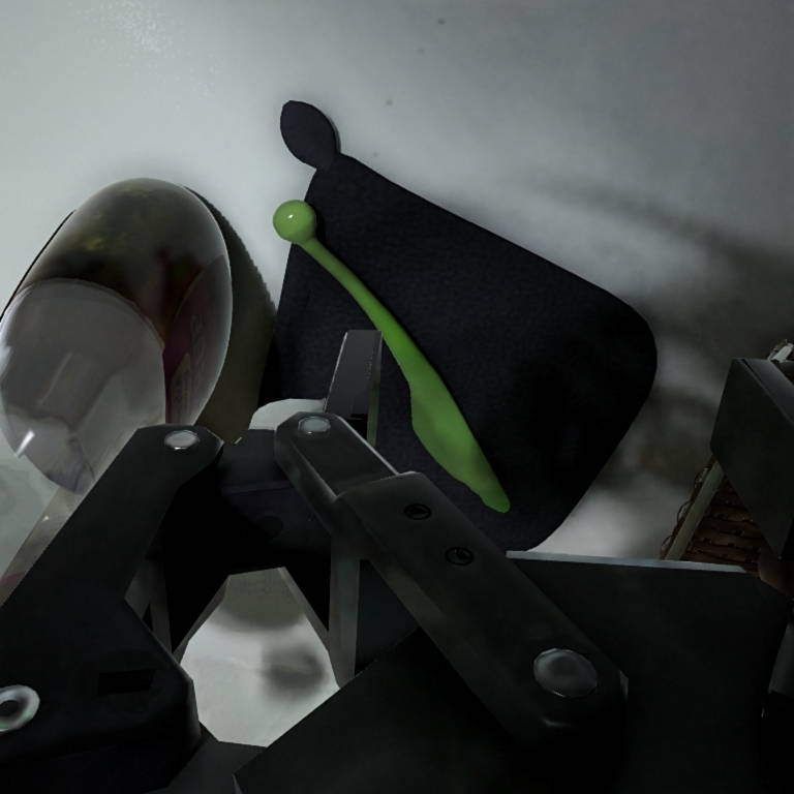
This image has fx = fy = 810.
How far forward must the end effector still travel before its fingertips come level with the green utensil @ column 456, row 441? 131 millimetres or so.
How do I get my jaws over to pixel column 11, row 192? Need all three directions. 182 millimetres to the left, 2 millimetres up and 142 millimetres forward.
Measure the gap from the fingertips to pixel column 384, row 240. 141 millimetres in a straight line.
quick one: wrist camera frame, up or down for the fingers to point at the green utensil Down, in the image.
